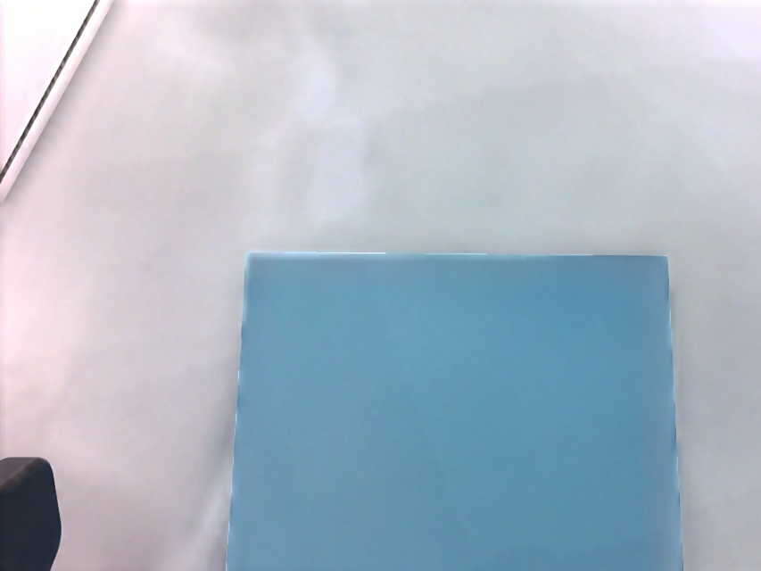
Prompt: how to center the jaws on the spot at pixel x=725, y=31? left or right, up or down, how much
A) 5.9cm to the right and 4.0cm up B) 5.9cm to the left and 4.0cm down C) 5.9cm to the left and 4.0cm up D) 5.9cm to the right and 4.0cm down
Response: A

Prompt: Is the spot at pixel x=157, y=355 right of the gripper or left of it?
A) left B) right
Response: A

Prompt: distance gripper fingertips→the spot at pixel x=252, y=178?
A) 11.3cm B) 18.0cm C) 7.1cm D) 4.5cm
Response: A

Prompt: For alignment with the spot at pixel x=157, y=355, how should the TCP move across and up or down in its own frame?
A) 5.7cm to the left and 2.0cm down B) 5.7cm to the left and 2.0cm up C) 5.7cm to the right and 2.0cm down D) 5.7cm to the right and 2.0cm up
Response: A

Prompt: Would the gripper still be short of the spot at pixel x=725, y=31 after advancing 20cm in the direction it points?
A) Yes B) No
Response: B

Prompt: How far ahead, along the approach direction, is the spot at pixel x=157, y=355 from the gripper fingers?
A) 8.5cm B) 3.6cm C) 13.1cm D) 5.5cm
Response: A

